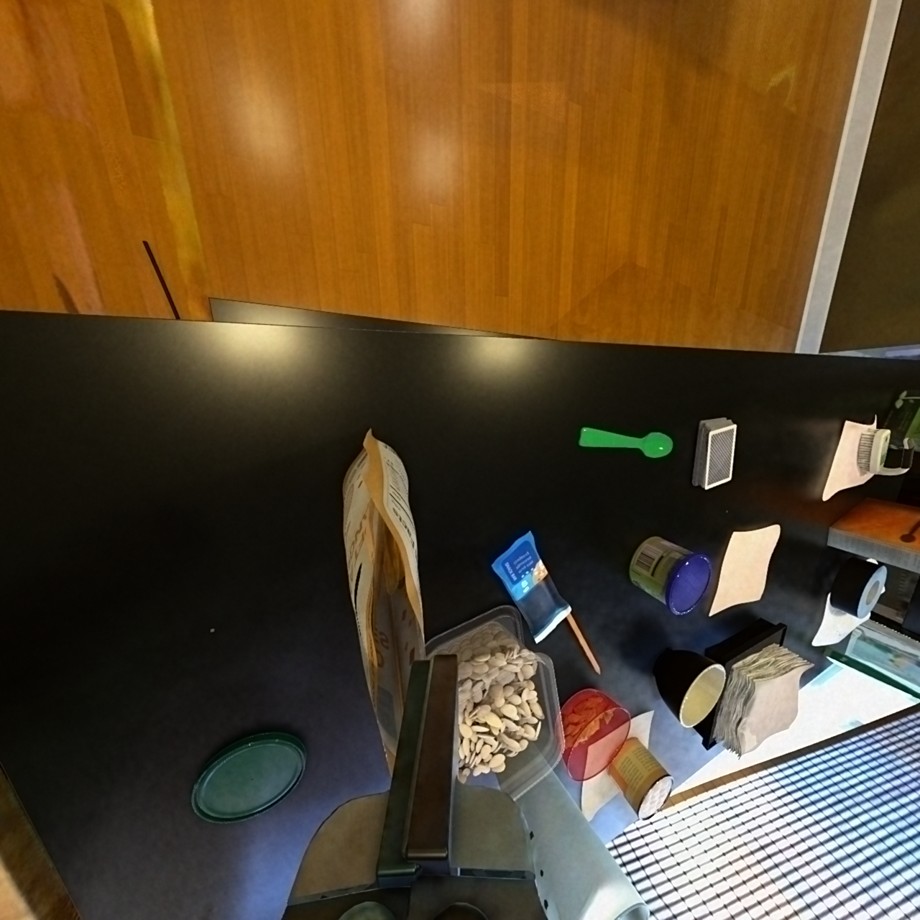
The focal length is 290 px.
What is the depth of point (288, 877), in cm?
31.5
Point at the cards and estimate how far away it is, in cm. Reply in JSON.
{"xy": [719, 447], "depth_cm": 43.1}
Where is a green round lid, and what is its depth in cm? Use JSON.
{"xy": [222, 790], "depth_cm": 26.3}
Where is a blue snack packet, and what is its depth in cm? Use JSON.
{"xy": [523, 577], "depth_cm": 33.8}
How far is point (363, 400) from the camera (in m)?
0.247
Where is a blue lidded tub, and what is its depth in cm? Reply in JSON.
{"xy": [655, 575], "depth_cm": 39.8}
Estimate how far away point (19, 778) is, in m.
0.210
